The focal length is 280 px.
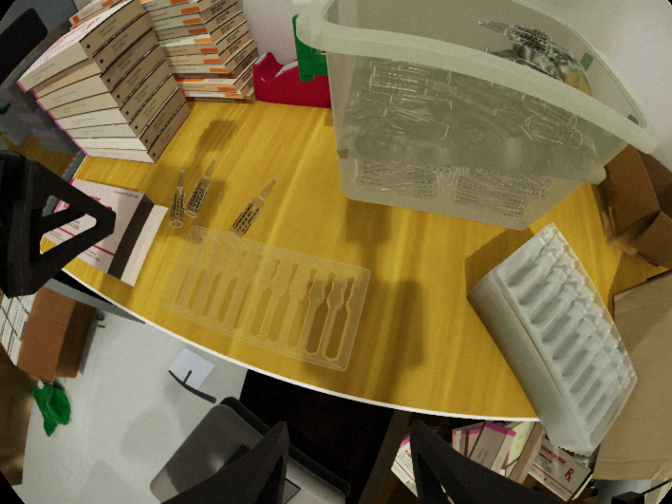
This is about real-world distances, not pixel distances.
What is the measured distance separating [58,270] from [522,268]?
1.134ft

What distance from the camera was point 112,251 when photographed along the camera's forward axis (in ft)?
0.851

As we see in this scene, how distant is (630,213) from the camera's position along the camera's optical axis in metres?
0.227

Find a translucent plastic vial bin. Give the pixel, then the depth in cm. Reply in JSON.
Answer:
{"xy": [413, 66], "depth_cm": 13.0}

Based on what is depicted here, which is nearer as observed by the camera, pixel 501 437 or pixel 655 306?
pixel 655 306

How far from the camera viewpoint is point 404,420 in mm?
519

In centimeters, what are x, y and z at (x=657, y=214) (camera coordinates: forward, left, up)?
(18.1, -39.9, 4.4)

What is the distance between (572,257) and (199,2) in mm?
478

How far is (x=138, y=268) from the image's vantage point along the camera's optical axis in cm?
27.5

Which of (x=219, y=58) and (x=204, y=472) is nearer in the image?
(x=219, y=58)

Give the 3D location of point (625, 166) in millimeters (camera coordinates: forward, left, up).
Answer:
(238, -417, 121)

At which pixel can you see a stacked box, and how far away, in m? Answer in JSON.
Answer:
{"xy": [134, 9], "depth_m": 0.185}

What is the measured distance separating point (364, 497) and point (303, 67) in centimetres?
82.4

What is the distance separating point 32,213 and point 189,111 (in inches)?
14.47

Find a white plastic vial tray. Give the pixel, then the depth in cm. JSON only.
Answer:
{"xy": [566, 343], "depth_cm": 18.9}

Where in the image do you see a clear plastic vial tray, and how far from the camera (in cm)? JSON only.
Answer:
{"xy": [214, 274], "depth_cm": 26.9}

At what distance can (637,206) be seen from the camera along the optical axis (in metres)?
0.215

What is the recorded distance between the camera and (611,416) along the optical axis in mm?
146

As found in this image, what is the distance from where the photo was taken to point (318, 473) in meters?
0.648

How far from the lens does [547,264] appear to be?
0.671ft

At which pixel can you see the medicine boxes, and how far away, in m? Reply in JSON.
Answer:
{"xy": [196, 62], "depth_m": 0.294}

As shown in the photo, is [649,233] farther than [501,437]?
No
